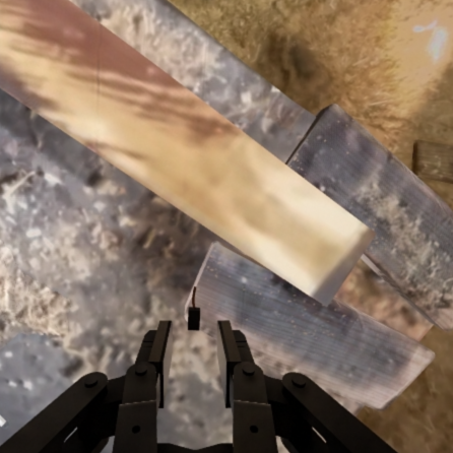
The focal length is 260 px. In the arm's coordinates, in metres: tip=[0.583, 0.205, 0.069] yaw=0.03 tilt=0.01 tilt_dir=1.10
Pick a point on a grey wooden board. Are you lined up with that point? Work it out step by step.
Grey wooden board: at (328, 157)
Where the gripper would land: (194, 316)
Error right in the image ≈ 0.090 m
Error up in the image ≈ 0.104 m
Image right, in the arm's axes = (cos(yaw), sin(yaw)) = (cos(0.03), sin(0.03)) = (1.000, 0.030)
Image up, in the arm's axes = (-sin(yaw), cos(yaw)) = (-0.030, 1.000)
Move = error right × image right + error up × image up = 0.090 × (1.000, 0.030) + 0.104 × (-0.030, 1.000) = (0.087, 0.107) m
New position = tip + move = (0.583, 0.205) + (0.087, 0.107) = (0.670, 0.312) m
Length of the move = √(0.087² + 0.107²) = 0.138 m
Lined up (within 0.02 m)? 0.138 ≥ 0.02, so no
